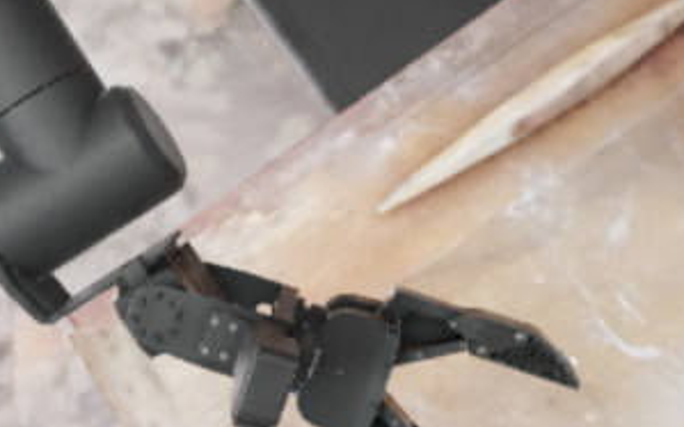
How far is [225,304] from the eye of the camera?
2.680ft

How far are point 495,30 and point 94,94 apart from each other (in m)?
0.425

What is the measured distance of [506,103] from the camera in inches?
43.21

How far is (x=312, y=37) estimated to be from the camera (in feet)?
5.166

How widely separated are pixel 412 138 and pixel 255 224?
14.4 cm

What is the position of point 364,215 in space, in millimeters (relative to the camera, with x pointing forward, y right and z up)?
(1124, 18, -2)

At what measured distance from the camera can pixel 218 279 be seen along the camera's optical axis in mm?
909

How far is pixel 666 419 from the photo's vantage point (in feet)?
3.420

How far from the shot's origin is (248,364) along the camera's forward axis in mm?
745

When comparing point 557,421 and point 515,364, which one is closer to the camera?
point 515,364

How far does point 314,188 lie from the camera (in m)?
1.137

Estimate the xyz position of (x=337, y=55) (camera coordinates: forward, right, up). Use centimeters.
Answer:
(156.2, -0.5, 17.3)

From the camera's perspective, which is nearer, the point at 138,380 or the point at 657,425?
the point at 657,425

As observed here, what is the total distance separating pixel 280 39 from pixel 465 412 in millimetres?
662

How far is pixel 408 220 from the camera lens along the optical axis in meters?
1.116

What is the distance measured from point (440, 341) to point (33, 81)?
0.289 m

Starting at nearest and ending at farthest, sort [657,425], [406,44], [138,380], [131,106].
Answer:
[131,106] → [657,425] → [138,380] → [406,44]
